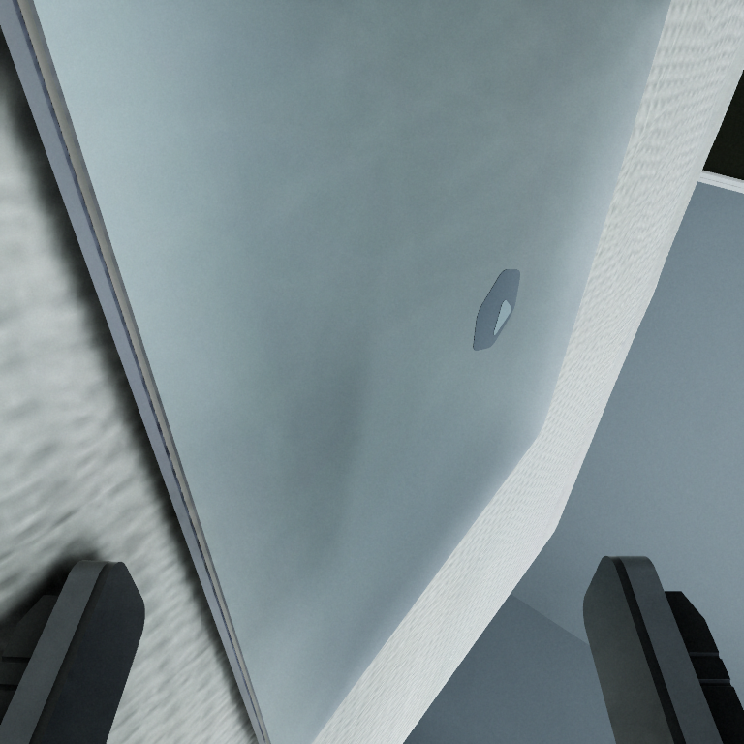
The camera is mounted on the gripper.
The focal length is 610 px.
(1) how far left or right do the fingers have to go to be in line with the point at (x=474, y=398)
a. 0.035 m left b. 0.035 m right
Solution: b
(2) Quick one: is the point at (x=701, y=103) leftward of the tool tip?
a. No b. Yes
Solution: a
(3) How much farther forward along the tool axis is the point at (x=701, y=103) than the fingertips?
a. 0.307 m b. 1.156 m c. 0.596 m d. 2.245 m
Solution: a
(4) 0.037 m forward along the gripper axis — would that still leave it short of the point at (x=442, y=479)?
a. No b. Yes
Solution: b
